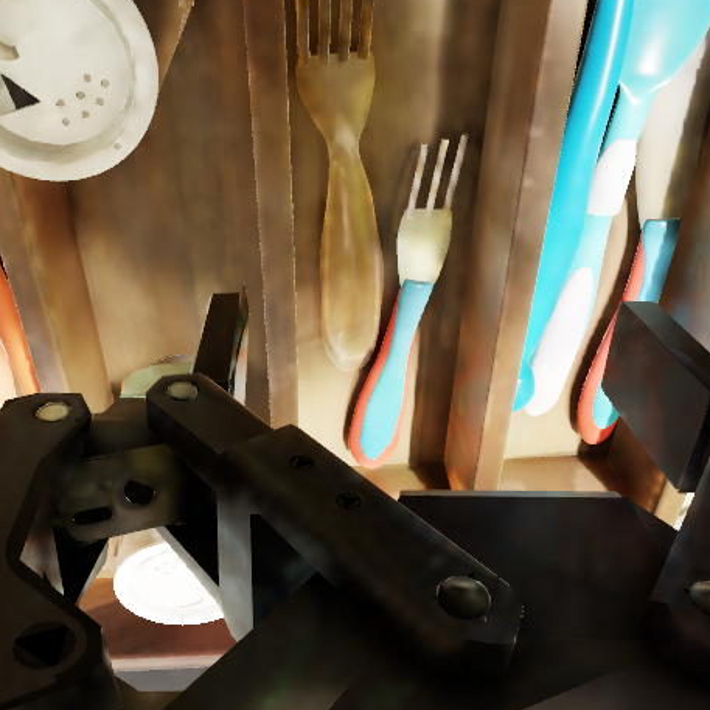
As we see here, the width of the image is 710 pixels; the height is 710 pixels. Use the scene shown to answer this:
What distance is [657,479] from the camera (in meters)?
0.292

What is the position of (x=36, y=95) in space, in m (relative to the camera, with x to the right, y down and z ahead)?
(-0.058, -0.047, 0.139)

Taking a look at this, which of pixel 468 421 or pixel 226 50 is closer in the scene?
pixel 226 50

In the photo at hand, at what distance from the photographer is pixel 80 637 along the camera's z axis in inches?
2.92

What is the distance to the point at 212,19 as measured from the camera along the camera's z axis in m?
0.215

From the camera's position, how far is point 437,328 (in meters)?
0.288

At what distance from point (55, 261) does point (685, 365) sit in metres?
0.173

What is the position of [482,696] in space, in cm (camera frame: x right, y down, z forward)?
(1.2, 3.3, 7.5)

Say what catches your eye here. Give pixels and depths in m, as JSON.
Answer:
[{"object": "amber fork", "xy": [328, 80], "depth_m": 0.226}, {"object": "turquoise baby spoon", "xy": [657, 13], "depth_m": 0.223}]

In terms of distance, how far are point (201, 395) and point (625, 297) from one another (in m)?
0.202

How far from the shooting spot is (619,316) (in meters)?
0.166

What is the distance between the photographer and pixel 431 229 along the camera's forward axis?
0.258m

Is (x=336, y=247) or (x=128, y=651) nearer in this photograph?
(x=336, y=247)

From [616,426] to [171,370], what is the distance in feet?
0.786

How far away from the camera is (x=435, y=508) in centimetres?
10.1

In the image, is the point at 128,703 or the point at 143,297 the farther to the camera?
the point at 143,297

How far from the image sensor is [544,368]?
291mm

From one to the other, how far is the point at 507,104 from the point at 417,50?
0.102ft
